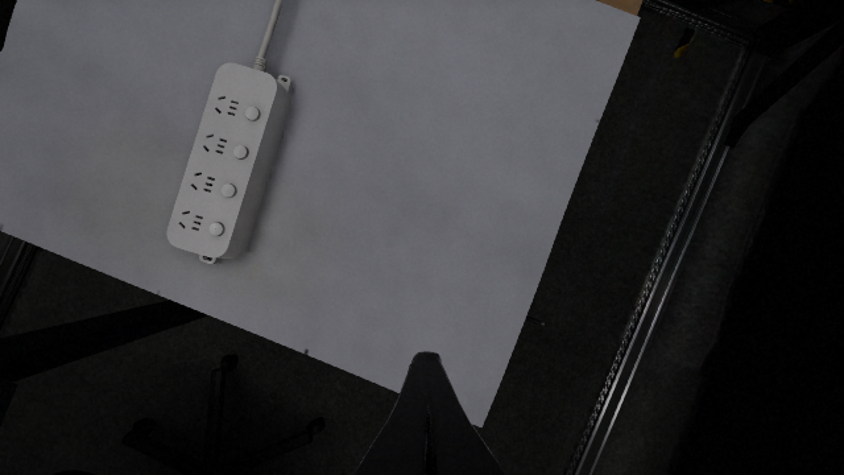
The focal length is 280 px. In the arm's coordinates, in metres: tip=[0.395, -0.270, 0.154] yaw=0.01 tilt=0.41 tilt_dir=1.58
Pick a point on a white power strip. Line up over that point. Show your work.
White power strip: at (239, 168)
Spot straight below the gripper: (423, 278)
Gap right in the picture: about -0.193 m
Gap up in the picture: about 0.119 m
Picture right, in the arm's axes = (cos(yaw), sin(yaw)) = (cos(0.01), sin(0.01)) = (1.000, 0.010)
Picture up, in the arm's axes = (-sin(yaw), cos(yaw)) = (-0.010, 1.000)
Move = gap right * picture right + gap up * picture up = -0.193 * (1.000, 0.010) + 0.119 * (-0.010, 1.000) = (-0.194, 0.117) m
New position = tip + move = (0.395, -0.270) + (-0.194, 0.117) = (0.201, -0.153) m
Length of the move = sqrt((-0.194)^2 + 0.117^2) = 0.227 m
Already lined up (within 0.02 m)? 0.227 >= 0.02, so no
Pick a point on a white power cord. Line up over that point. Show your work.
White power cord: at (264, 42)
Spot straight below the gripper: (423, 278)
Gap right in the picture: about -0.172 m
Gap up in the picture: about 0.258 m
Picture right, in the arm's axes = (cos(yaw), sin(yaw)) = (cos(0.01), sin(0.01)) = (1.000, 0.010)
Picture up, in the arm's axes = (-sin(yaw), cos(yaw)) = (-0.010, 1.000)
Move = gap right * picture right + gap up * picture up = -0.172 * (1.000, 0.010) + 0.258 * (-0.010, 1.000) = (-0.175, 0.256) m
New position = tip + move = (0.395, -0.270) + (-0.175, 0.256) = (0.220, -0.014) m
Length of the move = sqrt((-0.175)^2 + 0.256^2) = 0.310 m
Already lined up (within 0.02 m)? 0.310 >= 0.02, so no
